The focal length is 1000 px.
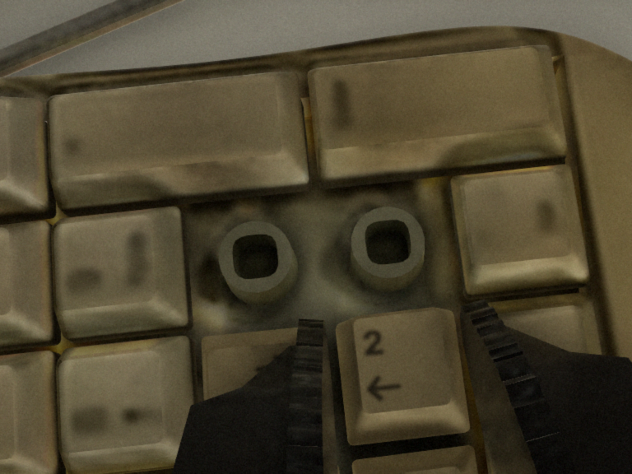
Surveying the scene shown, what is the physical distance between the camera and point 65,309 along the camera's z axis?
0.448ft

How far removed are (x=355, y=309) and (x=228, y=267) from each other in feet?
0.067

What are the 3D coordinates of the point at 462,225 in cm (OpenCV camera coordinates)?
(2.1, -0.2, 14.0)

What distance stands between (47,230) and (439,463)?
65 mm

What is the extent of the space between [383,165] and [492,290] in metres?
0.024

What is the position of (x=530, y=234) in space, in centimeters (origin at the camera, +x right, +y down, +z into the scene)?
(3.0, 0.0, 13.7)

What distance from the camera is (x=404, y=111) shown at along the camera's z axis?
14.2cm

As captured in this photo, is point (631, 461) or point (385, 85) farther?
point (385, 85)

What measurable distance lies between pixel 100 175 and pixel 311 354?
4.7 centimetres

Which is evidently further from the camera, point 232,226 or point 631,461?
point 232,226

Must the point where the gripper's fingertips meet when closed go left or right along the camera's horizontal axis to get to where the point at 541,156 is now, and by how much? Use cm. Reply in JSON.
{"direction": "right", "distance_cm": 2.2}

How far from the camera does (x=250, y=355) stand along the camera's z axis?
13.2 cm

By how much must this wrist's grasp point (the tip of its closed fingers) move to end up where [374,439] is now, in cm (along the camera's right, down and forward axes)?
(-0.3, 1.2, -0.4)

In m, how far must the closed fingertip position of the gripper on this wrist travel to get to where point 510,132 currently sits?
0.035

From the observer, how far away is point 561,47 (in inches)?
5.91

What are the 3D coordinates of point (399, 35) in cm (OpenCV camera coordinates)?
(1.3, -3.1, 15.3)

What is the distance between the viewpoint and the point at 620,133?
0.480 feet

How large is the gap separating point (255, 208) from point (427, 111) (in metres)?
0.031

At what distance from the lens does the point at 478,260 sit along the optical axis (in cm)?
13.6

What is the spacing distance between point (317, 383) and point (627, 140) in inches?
2.74

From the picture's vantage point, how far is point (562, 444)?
86mm

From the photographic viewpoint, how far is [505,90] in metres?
0.142

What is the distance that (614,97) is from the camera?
0.485 feet
